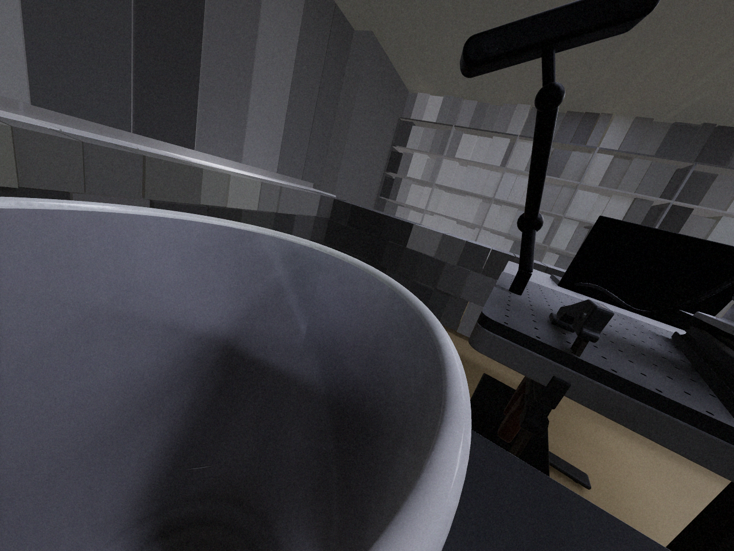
Tell me the distance between the spot at x=75, y=434 and the spot at x=282, y=272. Answer in cm. Roughly is fine.
7
Give the depth of the spot at x=223, y=259 relative to the camera. Answer in cm. Roughly is fine.
8
Taking depth into account, what's the distance between the spot at x=249, y=527 and the spot at x=328, y=349 (cm)? Roughly is fine.
9
Say the depth of the spot at x=282, y=272. Answer in cm. Roughly is fine.
8
